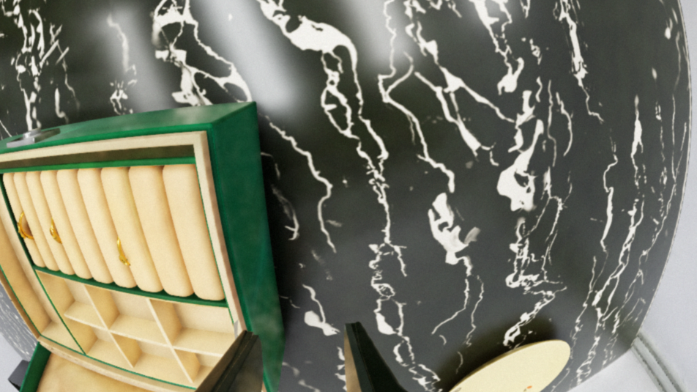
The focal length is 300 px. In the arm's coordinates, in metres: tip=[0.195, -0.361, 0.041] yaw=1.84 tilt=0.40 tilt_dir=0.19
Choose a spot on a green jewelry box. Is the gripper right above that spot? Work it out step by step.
Green jewelry box: at (66, 391)
Spot straight below the gripper: (321, 199)
Gap right in the picture: about -0.205 m
Gap up in the picture: about -0.145 m
Picture right, in the arm's axes = (cos(yaw), sin(yaw)) = (cos(1.84), sin(1.84)) = (-0.266, 0.964)
Picture up, in the arm's axes = (-sin(yaw), cos(yaw)) = (-0.964, -0.266)
Move = gap right * picture right + gap up * picture up = -0.205 * (-0.266, 0.964) + (-0.145) * (-0.964, -0.266) = (0.194, -0.159) m
Goal = tip + move = (0.195, -0.361) + (0.194, -0.159) = (0.389, -0.520) m
Distance to move = sqrt(0.194^2 + (-0.159)^2) = 0.251 m
Lined up (within 0.02 m)? 0.251 >= 0.02, so no
